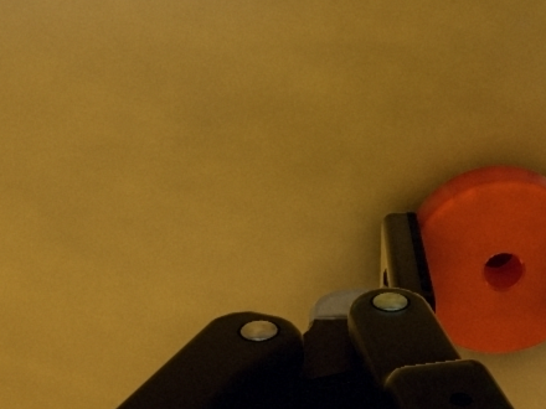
(1) At what distance from the camera does the point at (330, 265) appear (inches)? Leave out the unit.
Solution: 6.8
(2) What is the true 3D distance from the point at (237, 37) to the point at (493, 222) (inches)? Leave out the unit.
Solution: 2.2
(3) From the camera, how far is the point at (432, 374) (inches)? Leave out the unit.
Solution: 3.9
(4) Which lies at a shorter distance from the camera: the point at (529, 191) or the point at (489, 379)?
Solution: point at (489, 379)
(5) I need to know: is the point at (237, 37) nearer the camera than the point at (10, 325) is?
Solution: Yep.
(6) how far away is the point at (493, 222) from the camera in this shot
In inches, please. Leave out the unit.
Solution: 6.2
(7) Distance between the point at (489, 379) and the point at (330, 265) please
In inches, please. Leave out the unit.
Solution: 3.0
